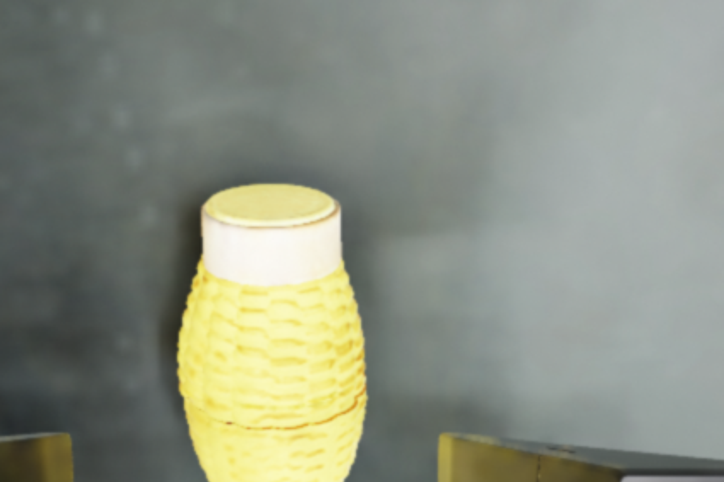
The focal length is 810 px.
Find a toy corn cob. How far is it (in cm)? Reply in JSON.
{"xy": [268, 361], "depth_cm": 15.1}
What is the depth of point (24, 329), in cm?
19.4
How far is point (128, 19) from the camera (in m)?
0.167
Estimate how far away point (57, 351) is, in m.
0.196
